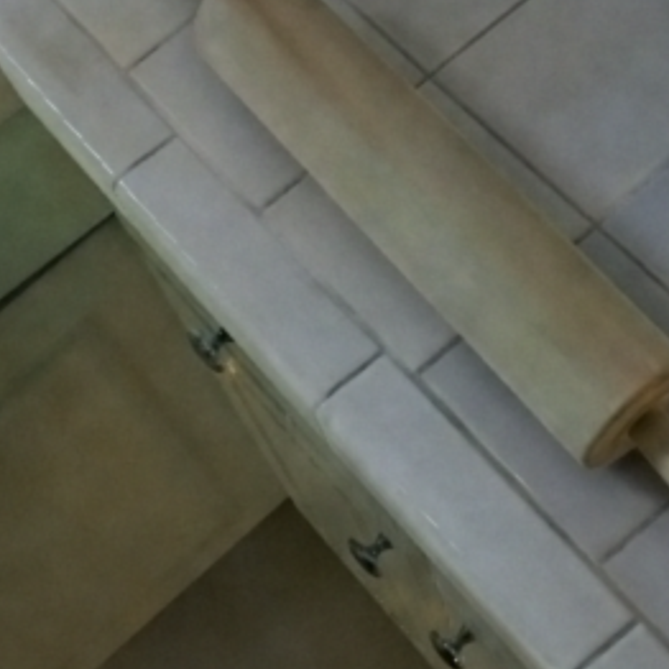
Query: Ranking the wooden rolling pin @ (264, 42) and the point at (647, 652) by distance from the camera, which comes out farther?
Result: The wooden rolling pin @ (264, 42).
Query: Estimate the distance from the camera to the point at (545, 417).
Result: Around 0.530 meters.
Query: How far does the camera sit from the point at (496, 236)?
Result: Around 0.540 meters.
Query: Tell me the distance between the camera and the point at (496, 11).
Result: Around 0.655 meters.
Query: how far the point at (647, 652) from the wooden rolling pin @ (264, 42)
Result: Around 0.303 meters.
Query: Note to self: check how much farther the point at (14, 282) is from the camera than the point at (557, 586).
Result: Around 0.335 meters.
